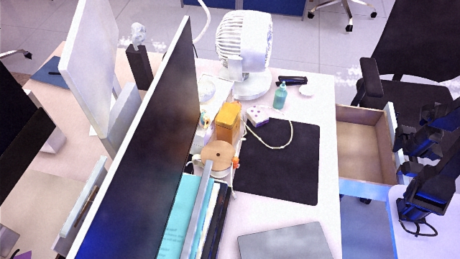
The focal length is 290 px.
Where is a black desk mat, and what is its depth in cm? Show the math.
Position in the image: (279, 177)
Edge pixels: (239, 152), (318, 165)
Apparent span = √((318 - 239)² + (165 - 152)²) = 80 px
Real span ≈ 25.2 cm
Distance from the camera = focal length · real span / apparent span = 290 · 25.2 / 80 = 91.3 cm
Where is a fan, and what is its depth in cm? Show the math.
Position in the image: (256, 47)
Edge pixels: (243, 10), (243, 100)
Apparent span = 100 - 10 = 90 px
Real span ≈ 30.1 cm
Distance from the camera = focal length · real span / apparent span = 290 · 30.1 / 90 = 97.0 cm
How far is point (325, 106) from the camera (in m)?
1.058
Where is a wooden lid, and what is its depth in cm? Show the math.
Position in the image: (223, 159)
Edge pixels: (201, 150), (231, 160)
Apparent span = √((231 - 201)² + (160 - 150)²) = 32 px
Real span ≈ 9.3 cm
Distance from the camera = focal length · real span / apparent span = 290 · 9.3 / 32 = 84.3 cm
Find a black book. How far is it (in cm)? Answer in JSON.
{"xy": [213, 232], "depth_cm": 73.5}
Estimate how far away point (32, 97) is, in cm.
79.5
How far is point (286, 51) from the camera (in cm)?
244.0
